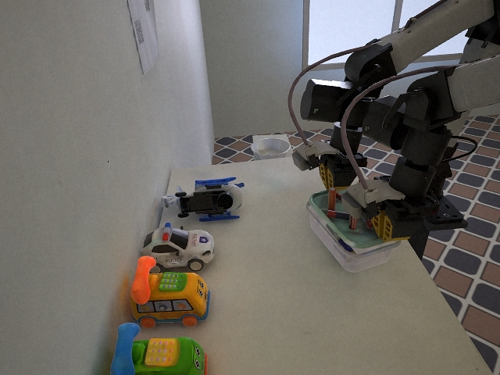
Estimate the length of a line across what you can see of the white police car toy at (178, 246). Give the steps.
Real size ≈ 13.7 cm
Endpoints: (140, 249), (213, 245)
Size in the image = √((213 − 140)² + (249 − 245)²) = 73 px
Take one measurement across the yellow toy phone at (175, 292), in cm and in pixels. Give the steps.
Real size ≈ 13.3 cm
Endpoints: (131, 292), (210, 292)
Size in the image = 210 − 131 = 79 px
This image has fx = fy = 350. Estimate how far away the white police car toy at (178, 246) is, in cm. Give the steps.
Distance from the camera = focal length × real size / size in the image = 350 × 13.7 / 73 = 65.7 cm
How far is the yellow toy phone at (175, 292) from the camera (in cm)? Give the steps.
Distance from the camera = focal length × real size / size in the image = 350 × 13.3 / 79 = 58.9 cm
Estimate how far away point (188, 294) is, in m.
0.54
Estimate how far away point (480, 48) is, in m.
0.62
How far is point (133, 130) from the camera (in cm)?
67.2
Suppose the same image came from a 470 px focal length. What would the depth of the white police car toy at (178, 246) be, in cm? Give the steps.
Distance from the camera = focal length × real size / size in the image = 470 × 13.7 / 73 = 88.2 cm
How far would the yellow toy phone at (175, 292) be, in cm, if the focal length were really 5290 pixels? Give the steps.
Distance from the camera = focal length × real size / size in the image = 5290 × 13.3 / 79 = 890.6 cm
